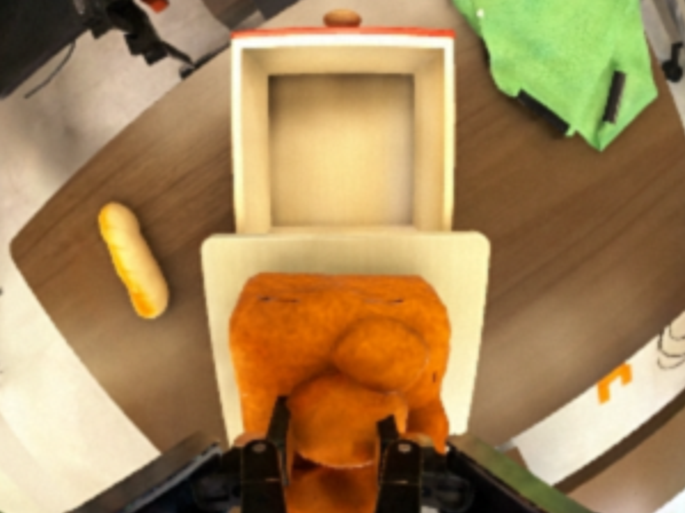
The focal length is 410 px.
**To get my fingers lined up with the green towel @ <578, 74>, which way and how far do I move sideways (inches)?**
Close to 7.6 in to the right.

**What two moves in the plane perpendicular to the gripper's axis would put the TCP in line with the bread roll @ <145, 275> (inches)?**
The gripper should go 5.9 in to the left and 1.1 in up.

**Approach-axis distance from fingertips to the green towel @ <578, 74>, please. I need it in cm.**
12.6 cm forward.

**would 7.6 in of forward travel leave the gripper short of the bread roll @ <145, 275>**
no

